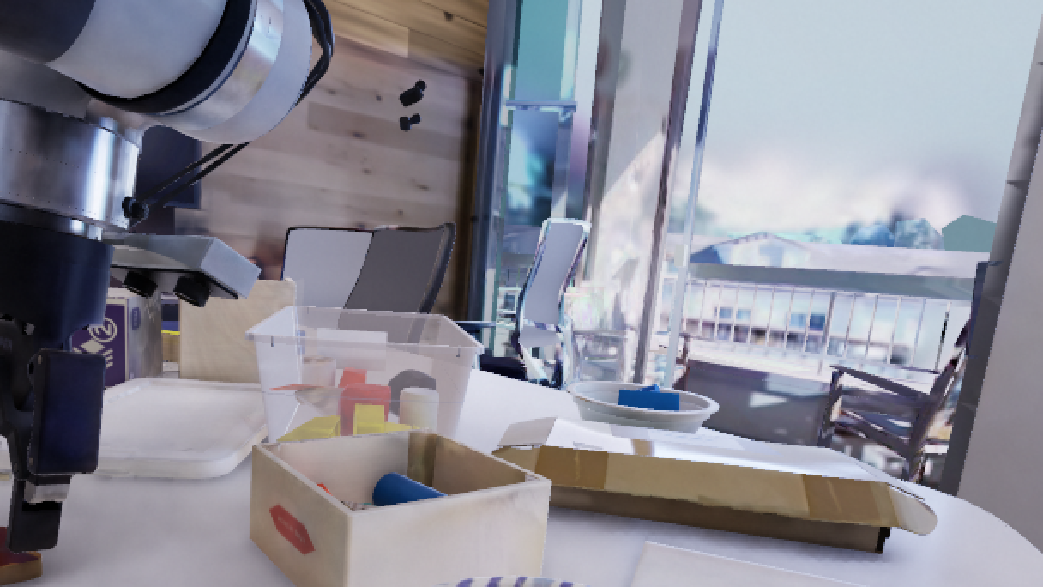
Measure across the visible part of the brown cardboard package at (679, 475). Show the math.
Physical size ~ 31.1 cm
Edge pixels: (497, 449), (934, 512)
Apparent size = sqrt((934 - 497)**2 + (512 - 449)**2) = 442 px
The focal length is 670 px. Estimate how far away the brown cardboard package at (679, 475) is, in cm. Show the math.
Distance = focal length * physical size / apparent size = 670 * 31.1 / 442 = 47.1 cm
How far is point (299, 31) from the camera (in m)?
0.326
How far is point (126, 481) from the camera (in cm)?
51.3
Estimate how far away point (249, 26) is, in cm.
29.5
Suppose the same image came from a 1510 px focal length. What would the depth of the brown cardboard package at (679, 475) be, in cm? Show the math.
Distance = focal length * physical size / apparent size = 1510 * 31.1 / 442 = 106.2 cm
